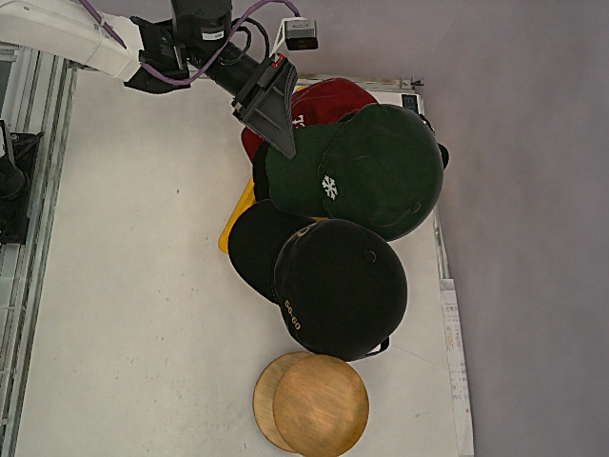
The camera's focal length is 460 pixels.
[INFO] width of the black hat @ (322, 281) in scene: 16.1 cm.
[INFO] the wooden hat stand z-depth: 55.3 cm.
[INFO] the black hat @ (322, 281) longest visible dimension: 27.2 cm.
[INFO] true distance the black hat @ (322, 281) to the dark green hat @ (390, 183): 14.4 cm.
